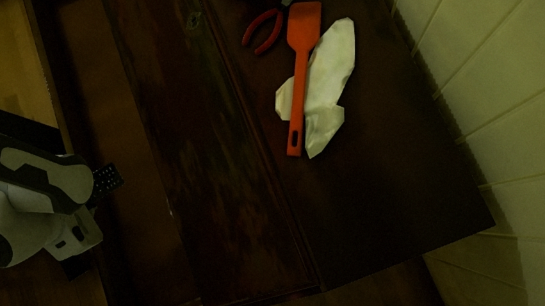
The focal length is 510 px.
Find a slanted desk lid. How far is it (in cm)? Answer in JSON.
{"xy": [157, 34], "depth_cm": 102.8}
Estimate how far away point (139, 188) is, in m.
1.366
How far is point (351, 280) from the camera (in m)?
0.766
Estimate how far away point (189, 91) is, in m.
0.963
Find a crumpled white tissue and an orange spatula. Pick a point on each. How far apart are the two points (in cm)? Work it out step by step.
Crumpled white tissue: pixel (326, 89), depth ≈ 82.5 cm
Orange spatula: pixel (301, 16), depth ≈ 85.9 cm
Difference in the image plane ≈ 12.7 cm
Depth difference = 85.9 - 82.5 = 3.4 cm
Straight-line distance = sqrt(difference in the image plane^2 + depth difference^2) = sqrt(12.7^2 + 3.4^2) = 13.1 cm
